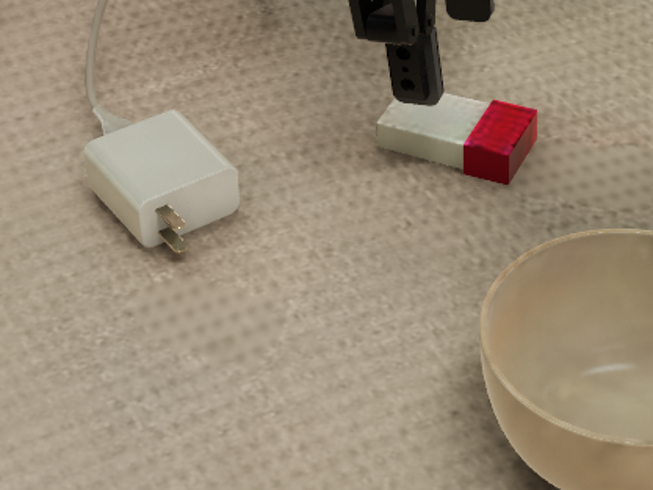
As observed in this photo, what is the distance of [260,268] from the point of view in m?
0.777

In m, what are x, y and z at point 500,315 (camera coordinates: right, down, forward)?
(0.067, 0.027, 0.681)

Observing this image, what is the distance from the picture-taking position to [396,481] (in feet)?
2.238

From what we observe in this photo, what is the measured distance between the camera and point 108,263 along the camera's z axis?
0.781 metres

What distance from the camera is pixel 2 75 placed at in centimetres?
88.7

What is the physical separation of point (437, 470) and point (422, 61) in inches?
7.32

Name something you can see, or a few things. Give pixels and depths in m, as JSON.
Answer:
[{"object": "beige bowl", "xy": [575, 345], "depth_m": 0.713}, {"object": "white charger plug", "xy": [190, 188], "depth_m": 0.780}, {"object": "red-white block", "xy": [400, 122], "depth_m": 0.829}]

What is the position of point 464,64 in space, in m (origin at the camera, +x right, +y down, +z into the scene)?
(0.069, -0.090, 0.889)

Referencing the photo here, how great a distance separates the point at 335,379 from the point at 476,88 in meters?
0.212

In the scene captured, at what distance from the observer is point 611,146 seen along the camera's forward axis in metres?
0.838

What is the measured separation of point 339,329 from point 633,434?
5.31 inches

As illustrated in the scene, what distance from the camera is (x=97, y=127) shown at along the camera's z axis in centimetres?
85.4

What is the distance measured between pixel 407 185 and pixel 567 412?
0.534 ft

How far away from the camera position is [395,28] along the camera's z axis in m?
0.737

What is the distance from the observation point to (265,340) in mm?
743
